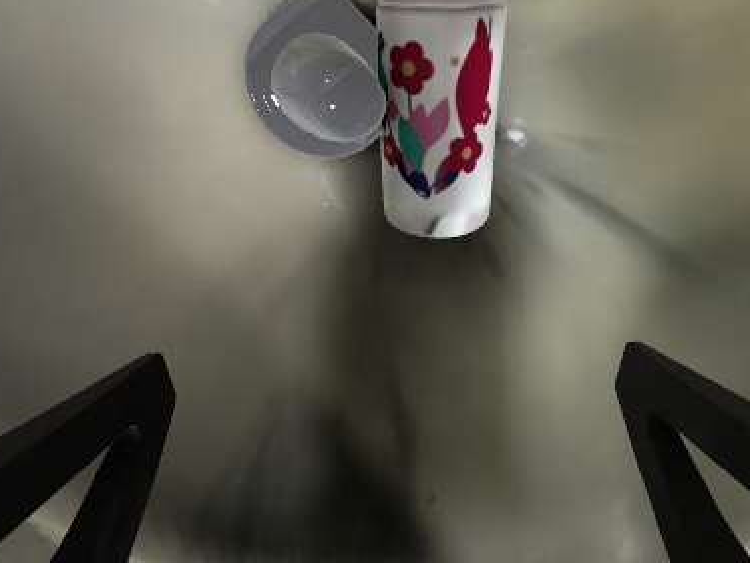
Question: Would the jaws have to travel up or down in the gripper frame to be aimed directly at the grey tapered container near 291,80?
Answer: up

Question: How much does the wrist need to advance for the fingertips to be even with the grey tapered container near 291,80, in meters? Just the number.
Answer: 0.20

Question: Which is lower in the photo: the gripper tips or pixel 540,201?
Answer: the gripper tips

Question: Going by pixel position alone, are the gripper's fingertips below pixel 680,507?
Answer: no

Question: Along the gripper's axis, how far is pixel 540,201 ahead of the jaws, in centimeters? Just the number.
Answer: 24

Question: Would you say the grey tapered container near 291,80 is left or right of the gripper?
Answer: left

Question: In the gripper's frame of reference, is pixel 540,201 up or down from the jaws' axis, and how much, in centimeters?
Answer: down: 7

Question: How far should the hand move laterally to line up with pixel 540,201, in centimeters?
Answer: right: 10

